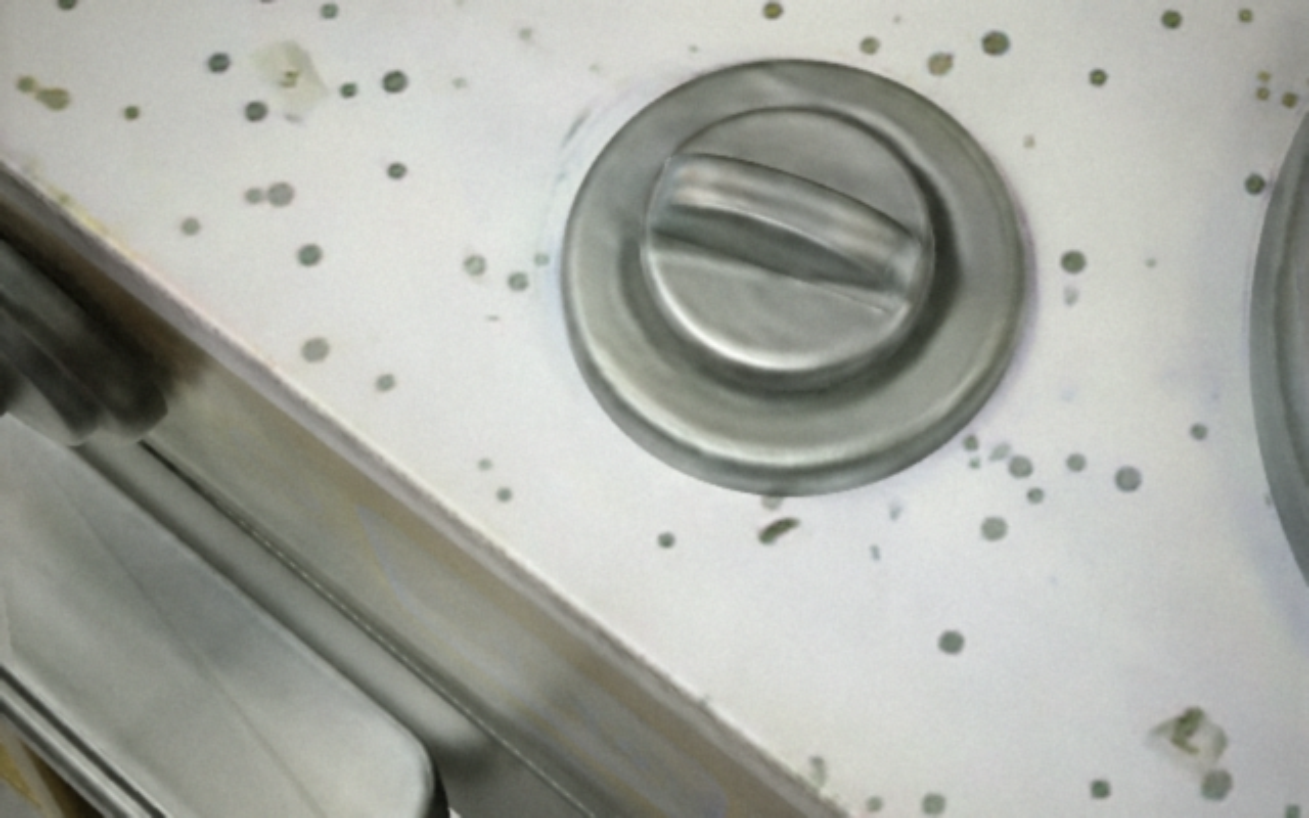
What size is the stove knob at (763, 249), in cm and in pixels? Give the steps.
Real span ≈ 3.3 cm
Opposite edges: (640, 249), (934, 249)
Apparent span = 934 - 640 = 294 px
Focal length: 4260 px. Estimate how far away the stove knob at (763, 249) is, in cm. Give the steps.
Distance from the camera = focal length * real span / apparent span = 4260 * 3.3 / 294 = 47.8 cm
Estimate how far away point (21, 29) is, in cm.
51.2
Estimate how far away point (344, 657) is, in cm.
61.0
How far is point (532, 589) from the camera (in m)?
0.49
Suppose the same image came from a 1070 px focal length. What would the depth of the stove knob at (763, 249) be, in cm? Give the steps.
Distance from the camera = focal length * real span / apparent span = 1070 * 3.3 / 294 = 12.0 cm
